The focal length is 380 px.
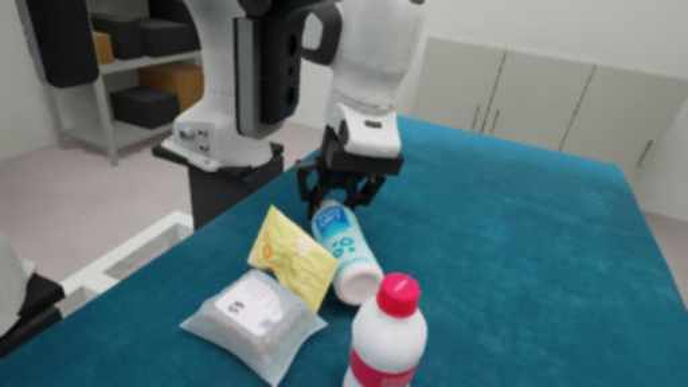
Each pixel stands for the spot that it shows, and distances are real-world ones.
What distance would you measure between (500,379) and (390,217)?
31.4 centimetres

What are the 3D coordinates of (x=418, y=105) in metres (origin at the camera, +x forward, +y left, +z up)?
(2.166, -0.423, 0.499)

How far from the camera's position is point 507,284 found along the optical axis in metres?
0.545

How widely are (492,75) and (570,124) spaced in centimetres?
46.2

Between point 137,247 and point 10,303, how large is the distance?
943 millimetres

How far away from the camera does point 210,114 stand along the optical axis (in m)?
0.704

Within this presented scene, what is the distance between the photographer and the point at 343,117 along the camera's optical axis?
1.471ft

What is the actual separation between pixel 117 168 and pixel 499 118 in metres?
2.114

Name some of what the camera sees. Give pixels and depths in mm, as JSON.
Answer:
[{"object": "yellow snack bag", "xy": [294, 269], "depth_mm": 429}, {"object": "translucent white packet", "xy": [260, 341], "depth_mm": 374}, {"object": "cola bottle", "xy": [390, 359], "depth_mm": 295}]

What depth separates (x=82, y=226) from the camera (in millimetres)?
1672

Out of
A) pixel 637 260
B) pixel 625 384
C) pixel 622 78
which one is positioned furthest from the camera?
pixel 622 78

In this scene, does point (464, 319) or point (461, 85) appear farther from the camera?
point (461, 85)

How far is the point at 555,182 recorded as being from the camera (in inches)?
34.44

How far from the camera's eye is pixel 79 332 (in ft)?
1.315

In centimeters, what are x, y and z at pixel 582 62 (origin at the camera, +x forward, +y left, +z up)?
(180.0, -112.3, 61.7)

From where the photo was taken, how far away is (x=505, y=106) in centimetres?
199.8

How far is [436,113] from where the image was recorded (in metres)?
2.149
